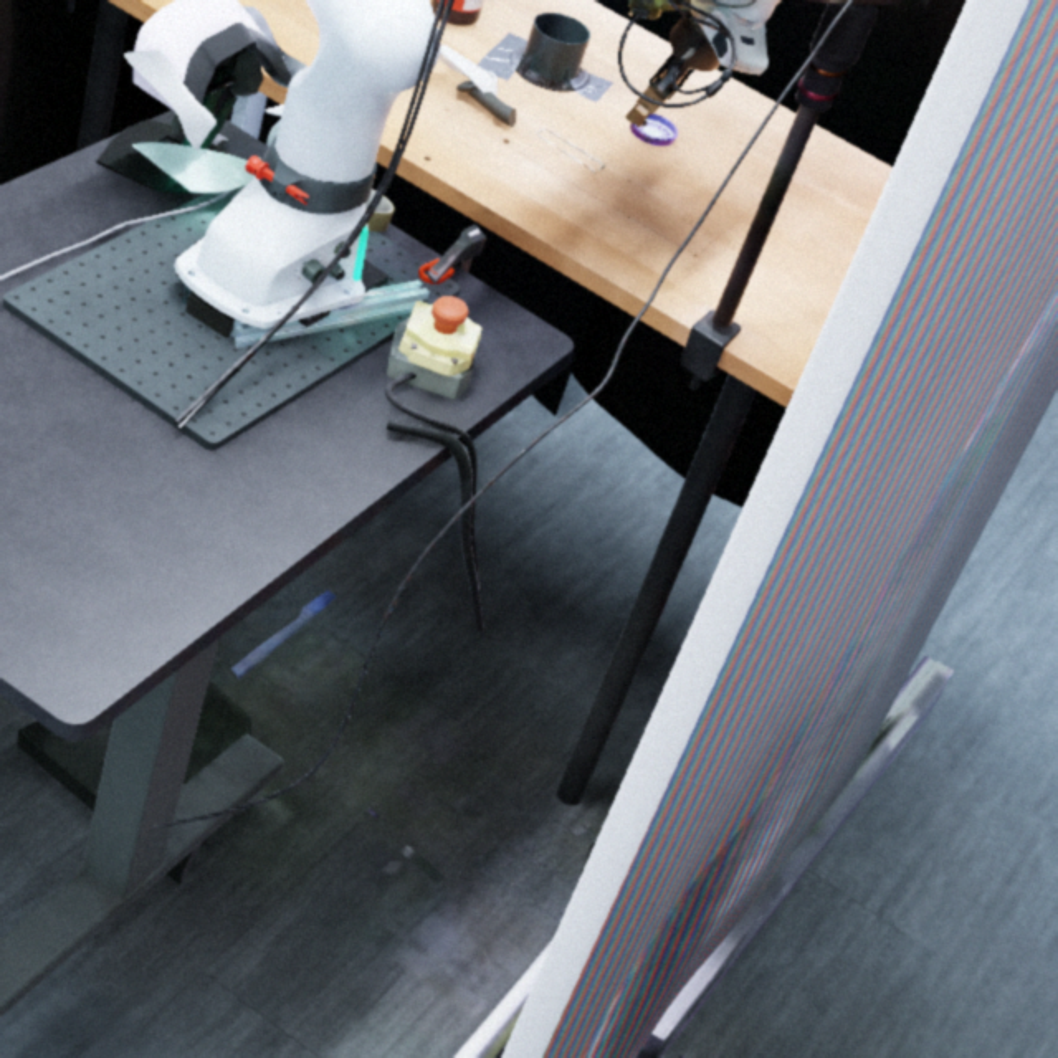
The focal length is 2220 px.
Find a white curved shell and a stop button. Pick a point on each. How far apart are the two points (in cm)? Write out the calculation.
White curved shell: at (189, 28), depth: about 248.0 cm
Stop button: at (455, 338), depth: about 245.1 cm
Difference in the image plane: about 45.9 cm
Depth difference = 248.0 - 245.1 = 2.9 cm
Total distance = sqrt(difference in the image plane^2 + depth difference^2) = sqrt(45.9^2 + 2.9^2) = 46.0 cm
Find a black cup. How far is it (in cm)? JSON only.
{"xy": [559, 68], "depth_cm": 299.8}
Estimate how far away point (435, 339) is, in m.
2.44
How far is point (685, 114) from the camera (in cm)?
305.3
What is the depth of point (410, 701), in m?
3.30
